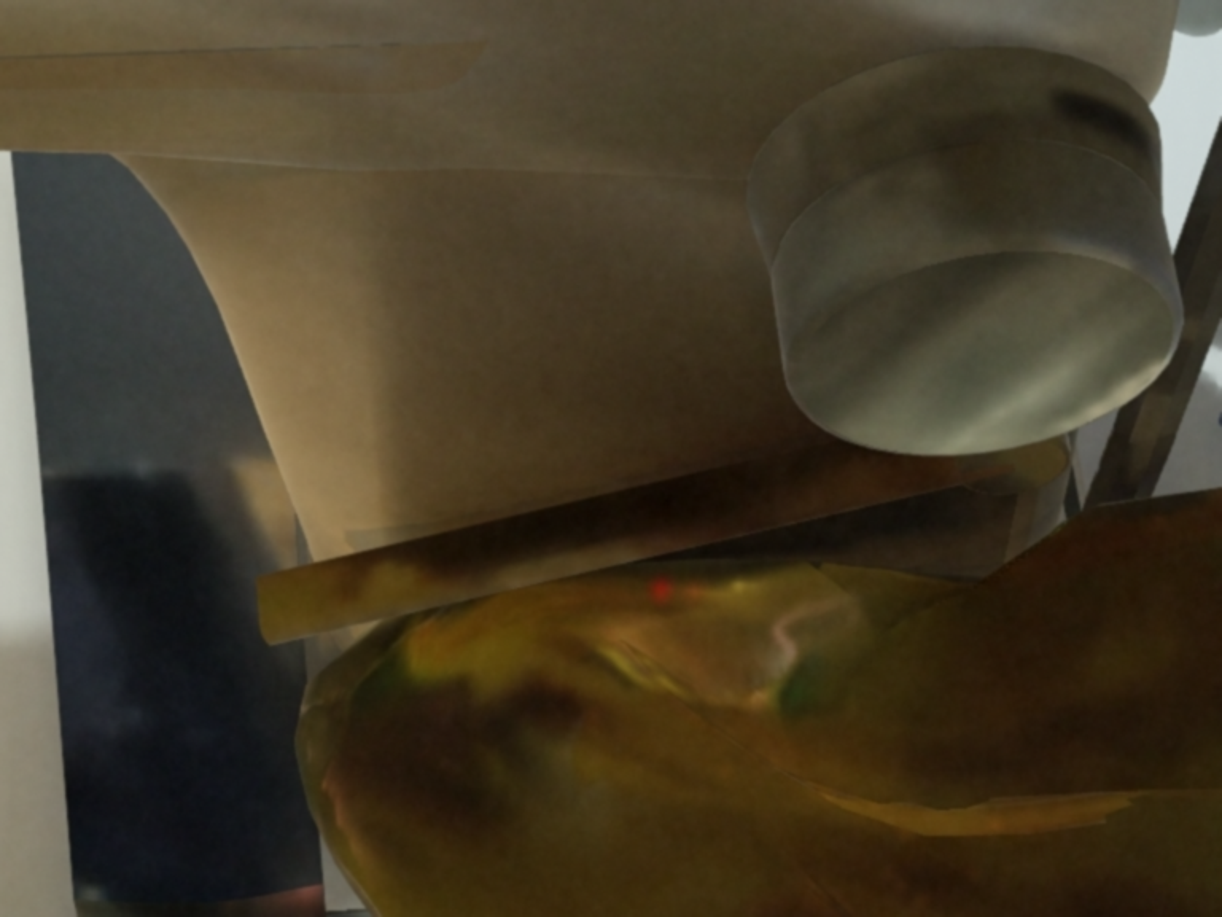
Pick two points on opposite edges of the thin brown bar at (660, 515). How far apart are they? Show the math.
Real span ≈ 1.0 cm
Endpoints: (654, 482), (668, 552)
Span in pixels = √((668 − 654)² + (552 − 482)²) = 71 px
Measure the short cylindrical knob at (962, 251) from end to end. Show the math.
Real span ≈ 4.8 cm
Endpoints: (771, 283), (1164, 218)
Span in pixels = √((1164 − 771)² + (283 − 218)²) = 398 px
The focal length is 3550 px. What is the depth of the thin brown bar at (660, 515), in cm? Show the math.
Distance = focal length × real span ÷ span in pixels = 3550 × 1.0 ÷ 71 = 50.0 cm
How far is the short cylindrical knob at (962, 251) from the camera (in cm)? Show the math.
Distance = focal length × real span ÷ span in pixels = 3550 × 4.8 ÷ 398 = 42.8 cm
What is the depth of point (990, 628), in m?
0.51
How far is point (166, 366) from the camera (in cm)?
56.7
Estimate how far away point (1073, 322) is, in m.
0.43
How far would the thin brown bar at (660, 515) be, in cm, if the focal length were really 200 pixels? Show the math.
Distance = focal length × real span ÷ span in pixels = 200 × 1.0 ÷ 71 = 2.8 cm
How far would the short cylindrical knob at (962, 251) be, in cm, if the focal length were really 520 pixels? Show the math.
Distance = focal length × real span ÷ span in pixels = 520 × 4.8 ÷ 398 = 6.3 cm
